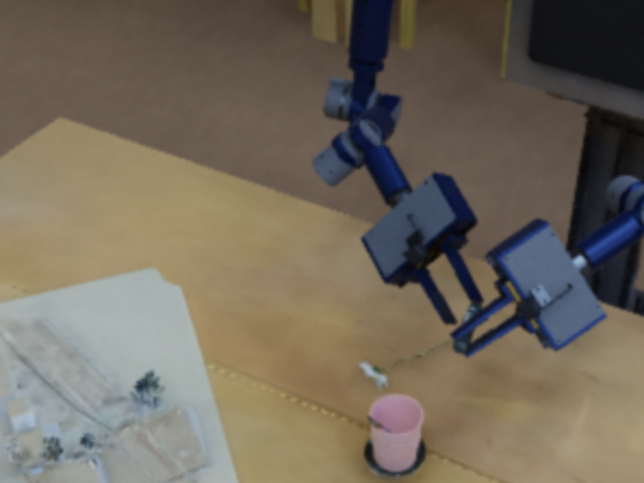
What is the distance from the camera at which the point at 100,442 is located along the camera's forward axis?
194.1 centimetres

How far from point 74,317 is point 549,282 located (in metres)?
0.879

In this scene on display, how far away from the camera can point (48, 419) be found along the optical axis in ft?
6.545

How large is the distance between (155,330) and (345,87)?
52.1cm

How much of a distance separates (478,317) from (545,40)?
0.478m

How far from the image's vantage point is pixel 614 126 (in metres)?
2.309

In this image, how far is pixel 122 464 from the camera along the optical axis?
192.5 cm

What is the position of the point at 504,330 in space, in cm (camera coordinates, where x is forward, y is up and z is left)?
(167.0, -11.7, -23.9)

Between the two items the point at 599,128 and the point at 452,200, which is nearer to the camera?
the point at 452,200

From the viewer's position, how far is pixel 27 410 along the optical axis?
6.441 ft

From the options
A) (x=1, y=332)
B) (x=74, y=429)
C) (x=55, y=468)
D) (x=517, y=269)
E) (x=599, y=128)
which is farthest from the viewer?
(x=599, y=128)

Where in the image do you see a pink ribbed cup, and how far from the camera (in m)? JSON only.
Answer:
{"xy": [393, 408], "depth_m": 1.886}

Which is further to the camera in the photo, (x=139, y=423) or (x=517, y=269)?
(x=139, y=423)

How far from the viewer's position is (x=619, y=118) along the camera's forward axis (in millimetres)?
2292

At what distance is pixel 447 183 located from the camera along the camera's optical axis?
177.9cm

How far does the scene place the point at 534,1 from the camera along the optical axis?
1870 mm

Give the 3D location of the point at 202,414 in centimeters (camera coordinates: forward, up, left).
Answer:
(200.0, -27.5, 18.9)

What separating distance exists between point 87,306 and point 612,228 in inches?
37.06
